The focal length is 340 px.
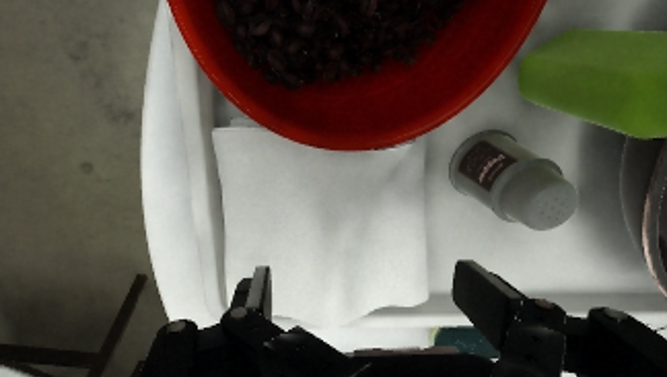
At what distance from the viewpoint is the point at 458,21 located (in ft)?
0.619

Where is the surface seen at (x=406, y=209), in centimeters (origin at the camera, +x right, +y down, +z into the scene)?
(4.6, 1.6, 23.3)

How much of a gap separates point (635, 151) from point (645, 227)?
4.6 cm

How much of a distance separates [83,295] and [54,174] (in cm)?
45.5

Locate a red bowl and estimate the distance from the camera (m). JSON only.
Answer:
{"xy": [435, 81], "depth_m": 0.185}

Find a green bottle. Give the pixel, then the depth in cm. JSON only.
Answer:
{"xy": [610, 85], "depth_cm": 16.8}

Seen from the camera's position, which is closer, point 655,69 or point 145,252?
point 655,69

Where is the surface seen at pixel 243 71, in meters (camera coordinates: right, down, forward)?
(-0.045, -0.056, 0.166)

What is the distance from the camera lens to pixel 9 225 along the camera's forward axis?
938 mm

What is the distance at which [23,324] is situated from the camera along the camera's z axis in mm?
1081

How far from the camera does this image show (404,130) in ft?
0.575

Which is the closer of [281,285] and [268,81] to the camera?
[268,81]

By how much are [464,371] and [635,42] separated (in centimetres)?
17.7

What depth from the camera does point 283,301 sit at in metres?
0.244

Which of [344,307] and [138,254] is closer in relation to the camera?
[344,307]

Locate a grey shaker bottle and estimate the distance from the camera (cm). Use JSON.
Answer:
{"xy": [507, 172], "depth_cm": 20.0}

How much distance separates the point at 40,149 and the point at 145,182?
95.5cm

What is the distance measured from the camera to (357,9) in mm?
185

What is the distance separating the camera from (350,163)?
7.34 inches

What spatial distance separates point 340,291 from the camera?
9.20 inches
